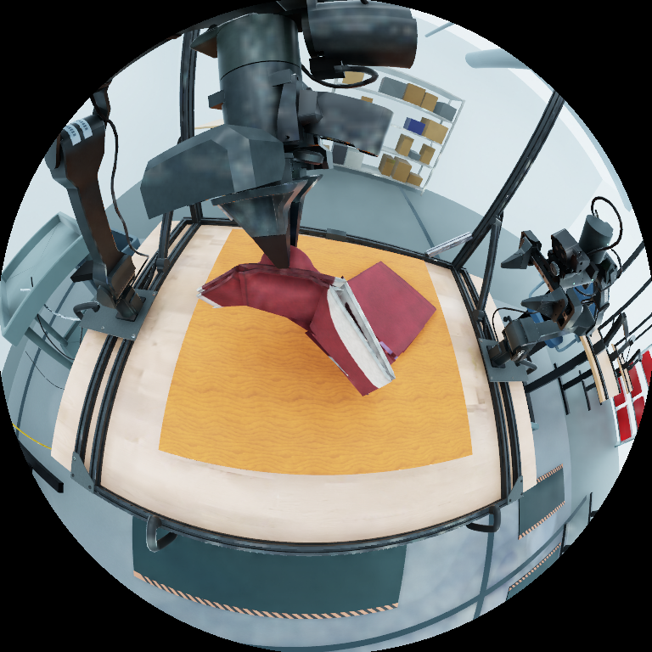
Q1. What's the distance between the point at <272, 356> and the point at <120, 318> (cm)?
A1. 36.7 centimeters

Q2. Is the point at <241, 439> less than 11 centimeters away from where the picture was taken? Reply YES or NO.
A2. NO

Q3. I need to know: is the point at <363, 388> nearer the camera than the point at <153, 260> is? Reply YES or NO.
A3. YES

Q4. From where this photo was taken, how far away is the point at <304, 376> (cm)?
A4. 32.2 centimeters

Q5. What's the distance from my viewpoint to the point at <506, 349> (cm)?
A5. 43.9 centimeters

Q6. Work out how far the point at <272, 356> is from the camera's viewpoint. Give it in cm.
A6. 32.9 centimeters

Q7. Can you tell how far the point at <120, 318> is from the camera (cm)?
A7. 34.7 centimeters

Q8. Could you work out the distance between the point at <241, 439> and the point at <304, 376> (cm)?
A8. 12.7 centimeters

